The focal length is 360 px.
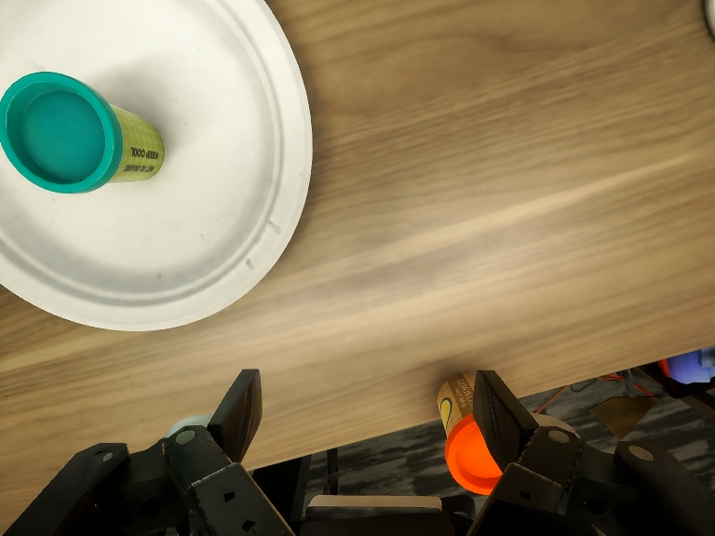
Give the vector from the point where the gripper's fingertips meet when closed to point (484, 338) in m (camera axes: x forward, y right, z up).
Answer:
(0.083, 0.081, 0.000)

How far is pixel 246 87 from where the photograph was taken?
20.2cm

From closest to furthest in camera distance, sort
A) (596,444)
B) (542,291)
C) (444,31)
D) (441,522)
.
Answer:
(441,522), (444,31), (542,291), (596,444)

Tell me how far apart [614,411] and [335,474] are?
1.486m

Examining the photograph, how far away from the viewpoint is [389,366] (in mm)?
242

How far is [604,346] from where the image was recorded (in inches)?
9.40

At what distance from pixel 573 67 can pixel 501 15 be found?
5.0cm

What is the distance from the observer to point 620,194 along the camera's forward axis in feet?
0.713

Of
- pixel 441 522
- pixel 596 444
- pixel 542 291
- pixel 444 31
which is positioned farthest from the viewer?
pixel 596 444

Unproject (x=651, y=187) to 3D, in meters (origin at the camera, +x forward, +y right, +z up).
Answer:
(0.216, 0.178, 0.049)

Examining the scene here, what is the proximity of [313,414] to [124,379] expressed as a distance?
131 millimetres

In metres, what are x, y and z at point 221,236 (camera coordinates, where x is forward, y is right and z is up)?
(0.221, -0.084, 0.019)

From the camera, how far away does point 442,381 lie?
244 mm

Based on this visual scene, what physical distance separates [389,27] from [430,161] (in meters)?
0.076

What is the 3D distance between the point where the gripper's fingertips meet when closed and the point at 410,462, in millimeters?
1567

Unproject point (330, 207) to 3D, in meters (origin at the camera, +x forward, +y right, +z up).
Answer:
(0.219, -0.017, 0.037)

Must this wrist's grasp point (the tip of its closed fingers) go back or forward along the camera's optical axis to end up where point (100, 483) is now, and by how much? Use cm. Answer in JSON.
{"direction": "back", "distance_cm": 7.3}

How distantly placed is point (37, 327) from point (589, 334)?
36.6 cm

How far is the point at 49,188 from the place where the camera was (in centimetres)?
16.0

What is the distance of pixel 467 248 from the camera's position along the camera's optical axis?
224 millimetres

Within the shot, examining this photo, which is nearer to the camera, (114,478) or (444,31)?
(114,478)

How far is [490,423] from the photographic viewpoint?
123 millimetres

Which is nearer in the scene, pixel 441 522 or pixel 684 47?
pixel 441 522

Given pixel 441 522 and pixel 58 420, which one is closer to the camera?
pixel 441 522

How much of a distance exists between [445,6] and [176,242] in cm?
20.7

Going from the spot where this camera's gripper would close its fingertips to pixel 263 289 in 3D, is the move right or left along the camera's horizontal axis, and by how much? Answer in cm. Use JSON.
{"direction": "left", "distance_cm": 6.4}

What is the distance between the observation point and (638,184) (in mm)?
216
